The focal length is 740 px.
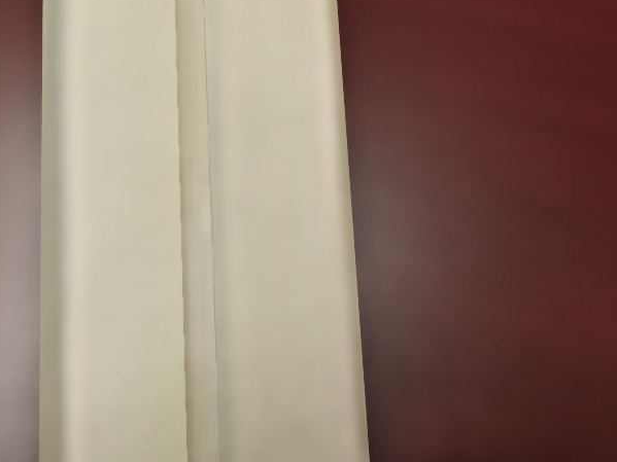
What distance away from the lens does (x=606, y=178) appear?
0.524 feet

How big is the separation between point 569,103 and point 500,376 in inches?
2.24

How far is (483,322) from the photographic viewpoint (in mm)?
150

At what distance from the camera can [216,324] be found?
120mm

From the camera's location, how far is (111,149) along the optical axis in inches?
4.81

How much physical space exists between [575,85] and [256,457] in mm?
100

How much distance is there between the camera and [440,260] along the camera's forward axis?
0.151 m

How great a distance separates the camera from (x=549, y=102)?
0.161m

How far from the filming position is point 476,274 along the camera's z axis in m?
0.152

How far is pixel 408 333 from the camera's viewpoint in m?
0.148

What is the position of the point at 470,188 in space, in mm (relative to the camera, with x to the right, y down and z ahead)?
(31, -8, 155)

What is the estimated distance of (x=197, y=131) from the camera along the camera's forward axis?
12.9 centimetres

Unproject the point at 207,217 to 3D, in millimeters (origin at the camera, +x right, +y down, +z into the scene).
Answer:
(-18, -2, 127)

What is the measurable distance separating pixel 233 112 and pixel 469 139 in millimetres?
53

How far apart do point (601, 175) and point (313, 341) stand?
0.073 meters

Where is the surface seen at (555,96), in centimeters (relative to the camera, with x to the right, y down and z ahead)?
(4.9, -2.7, 16.1)
